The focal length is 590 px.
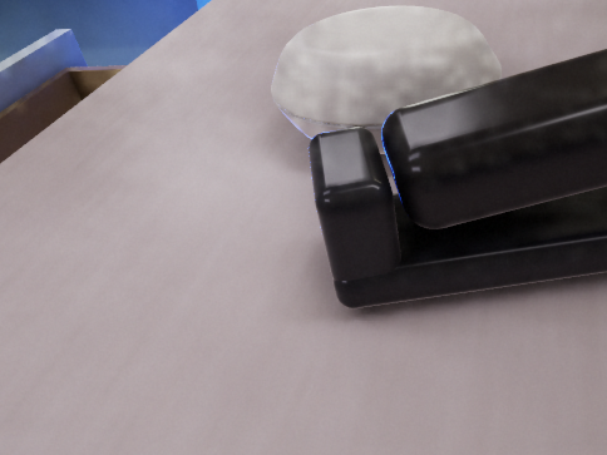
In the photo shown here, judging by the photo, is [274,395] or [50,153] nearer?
[274,395]

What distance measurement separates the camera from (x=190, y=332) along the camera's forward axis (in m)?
0.105

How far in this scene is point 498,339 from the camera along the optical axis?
9.0 centimetres

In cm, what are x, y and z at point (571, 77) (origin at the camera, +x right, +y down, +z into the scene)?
(4.1, -2.3, 8.7)

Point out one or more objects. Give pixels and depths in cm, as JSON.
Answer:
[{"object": "stapler", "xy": [519, 168], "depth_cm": 8.3}]

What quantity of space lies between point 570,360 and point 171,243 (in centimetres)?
8.1

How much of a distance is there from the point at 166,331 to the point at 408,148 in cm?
5.3

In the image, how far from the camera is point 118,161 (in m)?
0.162

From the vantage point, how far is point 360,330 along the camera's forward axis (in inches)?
3.83

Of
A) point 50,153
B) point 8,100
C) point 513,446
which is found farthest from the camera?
point 8,100

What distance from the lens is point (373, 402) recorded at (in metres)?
0.086

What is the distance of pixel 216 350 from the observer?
0.101 metres

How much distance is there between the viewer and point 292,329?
0.331 feet

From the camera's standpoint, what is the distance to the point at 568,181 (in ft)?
0.275

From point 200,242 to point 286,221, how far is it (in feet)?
0.060

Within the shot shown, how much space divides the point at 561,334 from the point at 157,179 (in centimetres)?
10.1

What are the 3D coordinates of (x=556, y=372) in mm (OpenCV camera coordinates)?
(36, 21, 83)

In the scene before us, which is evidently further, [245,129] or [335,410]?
[245,129]
